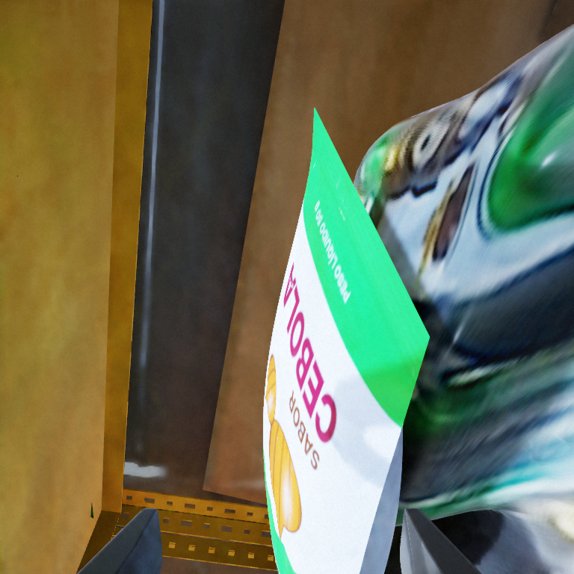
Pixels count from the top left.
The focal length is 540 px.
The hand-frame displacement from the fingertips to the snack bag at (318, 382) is 0.01 m right, 0.02 m up and 0.03 m forward.
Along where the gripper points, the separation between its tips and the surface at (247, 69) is 0.40 m.
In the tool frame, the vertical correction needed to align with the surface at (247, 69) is 0.09 m up.
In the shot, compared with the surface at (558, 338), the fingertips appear lower.
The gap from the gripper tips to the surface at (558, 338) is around 0.09 m.
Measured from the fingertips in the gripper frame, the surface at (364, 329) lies 0.02 m right, 0.04 m up and 0.02 m forward.
